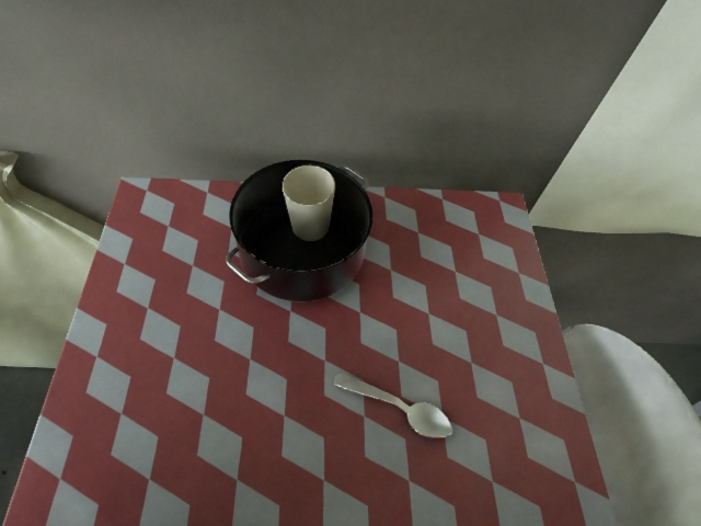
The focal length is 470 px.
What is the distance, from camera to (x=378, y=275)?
2.089ft

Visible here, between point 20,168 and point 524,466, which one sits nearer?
point 524,466

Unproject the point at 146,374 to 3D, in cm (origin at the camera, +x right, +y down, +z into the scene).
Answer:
(-23.5, 12.8, 53.8)

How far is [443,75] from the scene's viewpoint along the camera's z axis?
659 mm

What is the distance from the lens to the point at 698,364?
4.721ft

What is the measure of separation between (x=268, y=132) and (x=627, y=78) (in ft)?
1.644

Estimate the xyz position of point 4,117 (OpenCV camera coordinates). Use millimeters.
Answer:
(-530, -223, 701)

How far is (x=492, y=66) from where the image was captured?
649 millimetres

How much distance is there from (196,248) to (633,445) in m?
0.628

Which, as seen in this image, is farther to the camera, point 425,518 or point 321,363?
point 321,363

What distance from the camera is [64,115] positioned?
70.1 centimetres

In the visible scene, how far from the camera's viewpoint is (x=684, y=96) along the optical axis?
647 millimetres

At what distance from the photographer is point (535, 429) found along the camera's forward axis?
545 mm

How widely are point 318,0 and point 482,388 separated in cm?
50.4

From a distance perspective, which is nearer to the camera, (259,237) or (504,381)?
(504,381)

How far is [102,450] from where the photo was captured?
1.611ft

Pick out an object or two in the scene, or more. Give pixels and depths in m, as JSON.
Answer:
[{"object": "cream cup", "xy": [319, 190], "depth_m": 0.639}, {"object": "black cooking pot", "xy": [259, 223], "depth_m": 0.665}]

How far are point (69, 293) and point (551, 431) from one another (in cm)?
96.1
